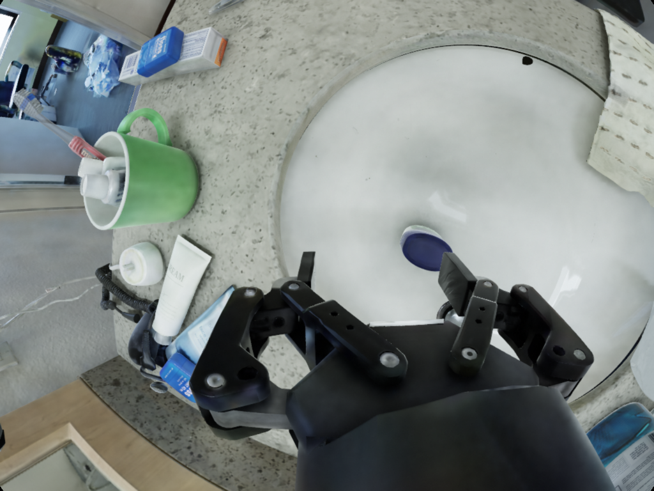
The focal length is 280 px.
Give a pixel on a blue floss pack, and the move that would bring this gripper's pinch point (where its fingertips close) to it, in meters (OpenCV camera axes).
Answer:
(150, 55), offset (-0.202, -0.191, 0.014)

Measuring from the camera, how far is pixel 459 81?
0.769ft

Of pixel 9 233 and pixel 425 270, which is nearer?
pixel 425 270

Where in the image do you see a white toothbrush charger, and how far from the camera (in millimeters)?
(144, 269), 236 millimeters

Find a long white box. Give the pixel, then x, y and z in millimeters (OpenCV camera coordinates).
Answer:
[201,41], at (-114, -185, 189)

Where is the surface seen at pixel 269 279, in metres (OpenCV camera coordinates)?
(-0.048, 0.028, 0.227)

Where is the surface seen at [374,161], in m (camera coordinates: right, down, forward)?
(0.052, -0.091, 0.292)

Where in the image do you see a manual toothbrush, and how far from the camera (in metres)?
[72, 143], 0.144 metres

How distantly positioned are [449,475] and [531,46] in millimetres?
287

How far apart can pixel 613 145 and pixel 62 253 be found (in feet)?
3.774

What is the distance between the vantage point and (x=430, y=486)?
0.090 feet

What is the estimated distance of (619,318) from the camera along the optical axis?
0.642ft

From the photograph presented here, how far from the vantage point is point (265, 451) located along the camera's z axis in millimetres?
245

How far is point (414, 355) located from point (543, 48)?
0.872 feet

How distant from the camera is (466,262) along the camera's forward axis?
31.2 centimetres

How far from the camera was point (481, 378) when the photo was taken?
0.069m

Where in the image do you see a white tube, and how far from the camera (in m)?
(179, 287), 0.230 m

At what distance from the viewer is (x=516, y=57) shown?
18.3 cm

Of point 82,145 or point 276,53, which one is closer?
point 82,145

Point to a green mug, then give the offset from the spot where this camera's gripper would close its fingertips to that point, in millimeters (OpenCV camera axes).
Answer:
(162, 181), offset (-159, -58, 13)

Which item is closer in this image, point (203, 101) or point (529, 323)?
point (529, 323)

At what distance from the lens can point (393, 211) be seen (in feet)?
1.037

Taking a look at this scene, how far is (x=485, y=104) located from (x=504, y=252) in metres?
0.175
